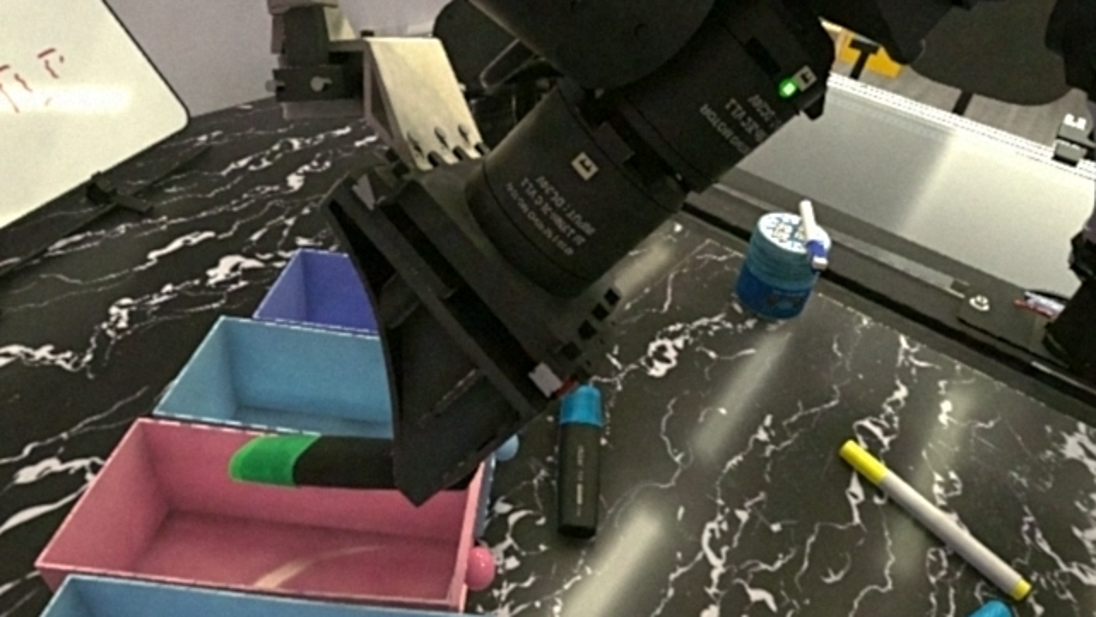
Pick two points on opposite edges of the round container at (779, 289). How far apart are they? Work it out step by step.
Actual span ≈ 6.0 cm
Endpoints: (739, 275), (806, 300)
Apparent span = √((806 − 739)² + (300 − 275)²) = 72 px
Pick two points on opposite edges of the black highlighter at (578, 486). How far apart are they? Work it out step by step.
Actual span ≈ 7.4 cm
Endpoints: (576, 538), (581, 422)
Apparent span = √((581 − 576)² + (538 − 422)²) = 116 px
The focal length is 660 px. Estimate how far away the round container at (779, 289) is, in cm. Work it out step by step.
Depth = focal length × actual span / apparent span = 660 × 6.0 / 72 = 55.0 cm
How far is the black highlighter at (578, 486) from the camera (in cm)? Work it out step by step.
Depth = focal length × actual span / apparent span = 660 × 7.4 / 116 = 42.1 cm
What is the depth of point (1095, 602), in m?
0.395
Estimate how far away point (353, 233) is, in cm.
21.6
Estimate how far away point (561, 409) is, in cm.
44.7
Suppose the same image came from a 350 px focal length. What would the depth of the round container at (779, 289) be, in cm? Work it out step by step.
Depth = focal length × actual span / apparent span = 350 × 6.0 / 72 = 29.2 cm
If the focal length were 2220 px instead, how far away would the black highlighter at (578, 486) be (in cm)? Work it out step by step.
Depth = focal length × actual span / apparent span = 2220 × 7.4 / 116 = 141.6 cm
